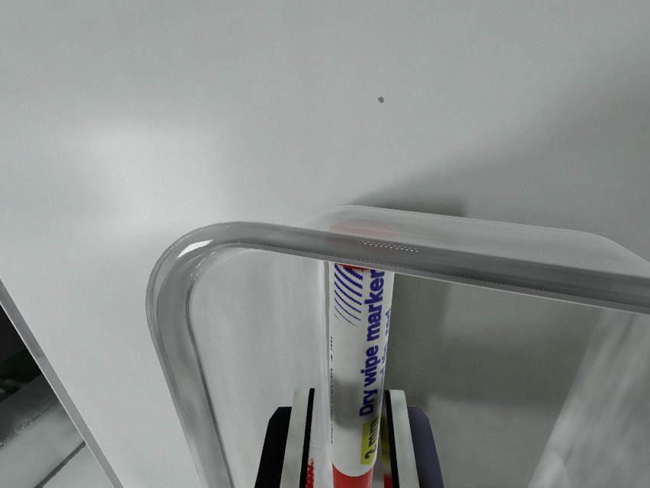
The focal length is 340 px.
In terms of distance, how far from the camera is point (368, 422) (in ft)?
0.37

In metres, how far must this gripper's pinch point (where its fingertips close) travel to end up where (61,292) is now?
0.16

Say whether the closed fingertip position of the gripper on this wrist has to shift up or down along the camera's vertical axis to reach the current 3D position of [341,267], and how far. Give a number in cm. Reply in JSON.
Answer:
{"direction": "up", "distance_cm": 4.8}

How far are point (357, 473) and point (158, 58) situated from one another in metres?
0.15

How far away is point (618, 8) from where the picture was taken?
2.38 inches

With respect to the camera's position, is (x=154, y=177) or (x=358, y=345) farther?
(x=154, y=177)

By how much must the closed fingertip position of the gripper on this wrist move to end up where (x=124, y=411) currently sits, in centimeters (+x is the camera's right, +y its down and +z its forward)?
(-13.2, 5.0, 10.7)

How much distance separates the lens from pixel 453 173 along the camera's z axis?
85 mm

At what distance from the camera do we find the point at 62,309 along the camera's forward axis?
0.19 m

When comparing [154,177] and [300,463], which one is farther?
[154,177]

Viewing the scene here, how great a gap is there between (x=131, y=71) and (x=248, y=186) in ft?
0.16

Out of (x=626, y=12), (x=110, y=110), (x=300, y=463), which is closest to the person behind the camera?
(x=626, y=12)

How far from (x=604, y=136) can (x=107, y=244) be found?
17.5 centimetres

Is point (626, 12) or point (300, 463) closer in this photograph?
point (626, 12)

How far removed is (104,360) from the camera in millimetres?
200

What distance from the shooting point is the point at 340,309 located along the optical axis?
93mm

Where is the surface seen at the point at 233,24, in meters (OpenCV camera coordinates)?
(-0.023, -0.057, 0.090)

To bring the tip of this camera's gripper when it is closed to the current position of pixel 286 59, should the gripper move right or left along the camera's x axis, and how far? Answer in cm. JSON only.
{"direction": "left", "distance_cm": 1.8}

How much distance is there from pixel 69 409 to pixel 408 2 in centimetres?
54.4

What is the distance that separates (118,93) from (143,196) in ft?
0.11

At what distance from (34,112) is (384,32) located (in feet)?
0.43

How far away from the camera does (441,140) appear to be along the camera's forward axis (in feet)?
0.27

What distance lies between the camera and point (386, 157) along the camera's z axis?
9.0cm

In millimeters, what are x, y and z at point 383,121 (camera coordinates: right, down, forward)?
(15, -31, 86)

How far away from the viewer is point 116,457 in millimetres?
262

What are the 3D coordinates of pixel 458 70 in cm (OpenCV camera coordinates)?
(3.0, -3.9, 7.5)

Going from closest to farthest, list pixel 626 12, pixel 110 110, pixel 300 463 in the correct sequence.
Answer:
pixel 626 12
pixel 300 463
pixel 110 110
